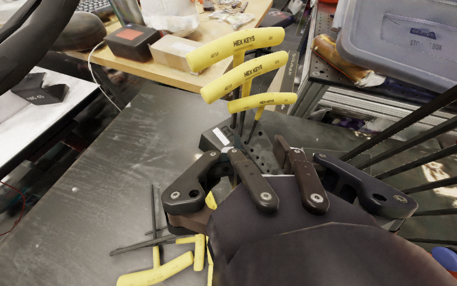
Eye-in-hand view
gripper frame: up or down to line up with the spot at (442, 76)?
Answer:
Go up.
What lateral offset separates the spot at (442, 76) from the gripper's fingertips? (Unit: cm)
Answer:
Something like 38.2 cm right.
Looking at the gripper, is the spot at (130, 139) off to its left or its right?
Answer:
Easy: left.
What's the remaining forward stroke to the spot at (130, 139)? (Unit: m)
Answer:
Around 0.149 m to go.
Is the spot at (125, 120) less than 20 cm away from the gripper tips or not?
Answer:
no
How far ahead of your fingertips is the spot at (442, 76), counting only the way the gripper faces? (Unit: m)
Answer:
The spot at (442, 76): 0.159 m.
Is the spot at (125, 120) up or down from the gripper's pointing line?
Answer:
The gripper should go down.
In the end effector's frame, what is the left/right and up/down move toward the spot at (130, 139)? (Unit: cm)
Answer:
Go 26.1 cm left and 6.1 cm down.
